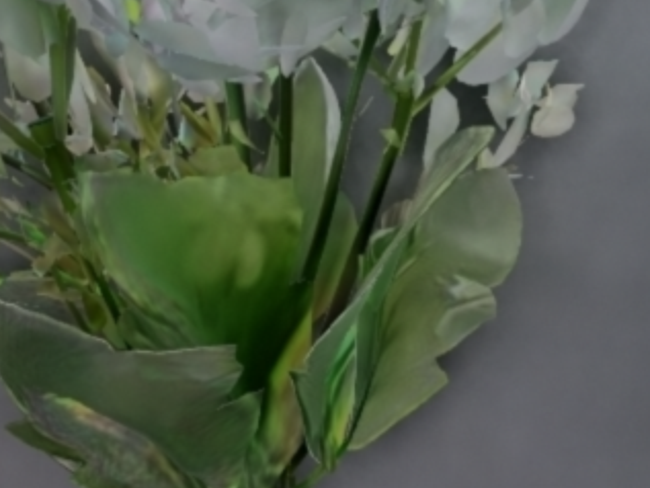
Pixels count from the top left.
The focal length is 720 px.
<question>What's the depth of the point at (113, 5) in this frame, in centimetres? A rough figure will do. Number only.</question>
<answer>7</answer>
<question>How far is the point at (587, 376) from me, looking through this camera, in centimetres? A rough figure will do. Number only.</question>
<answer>18</answer>
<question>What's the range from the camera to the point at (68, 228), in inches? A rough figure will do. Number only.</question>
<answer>5</answer>
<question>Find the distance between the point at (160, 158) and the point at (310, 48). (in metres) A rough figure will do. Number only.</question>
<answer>0.06</answer>
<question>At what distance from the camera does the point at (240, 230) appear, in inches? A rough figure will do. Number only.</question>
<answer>4</answer>
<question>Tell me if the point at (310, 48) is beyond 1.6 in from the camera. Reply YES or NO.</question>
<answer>YES</answer>
